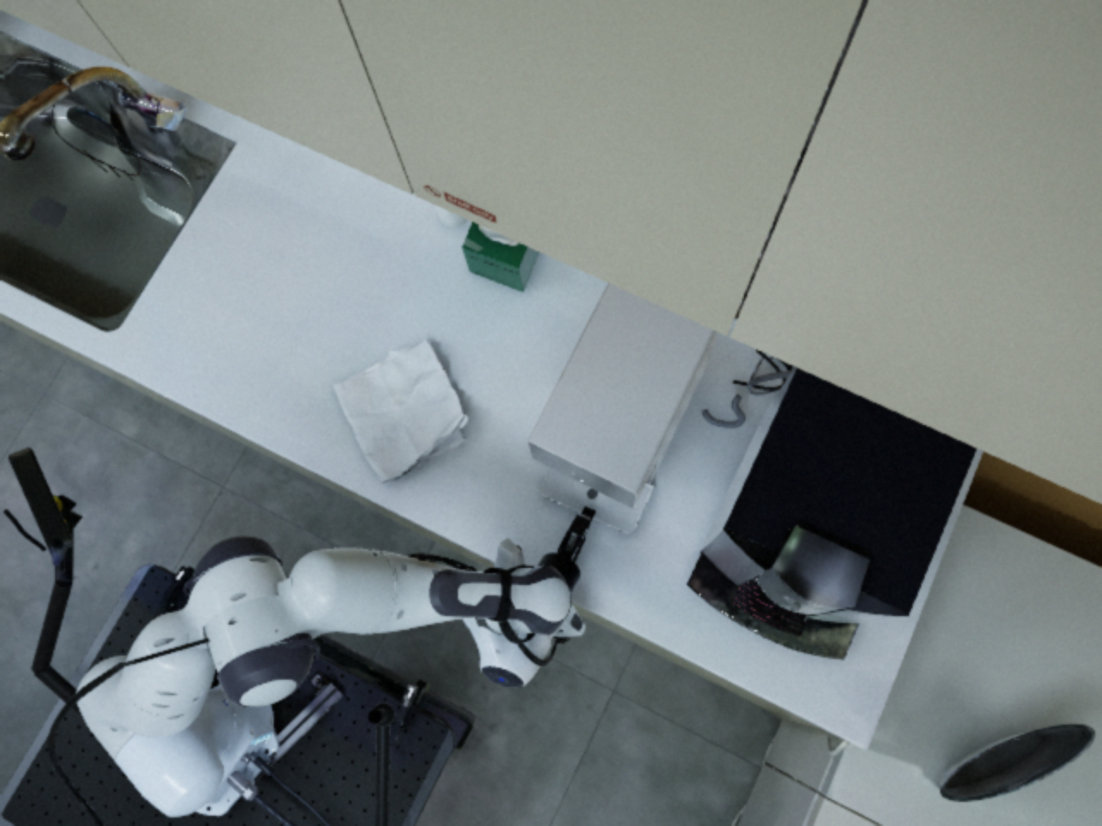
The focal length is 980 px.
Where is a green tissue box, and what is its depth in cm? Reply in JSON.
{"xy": [513, 269], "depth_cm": 175.3}
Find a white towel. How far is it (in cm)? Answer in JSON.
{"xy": [405, 405], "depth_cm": 178.4}
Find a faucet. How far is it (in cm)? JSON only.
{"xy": [23, 147], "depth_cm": 173.3}
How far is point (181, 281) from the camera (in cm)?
188.7
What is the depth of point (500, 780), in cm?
244.0
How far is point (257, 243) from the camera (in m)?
1.901
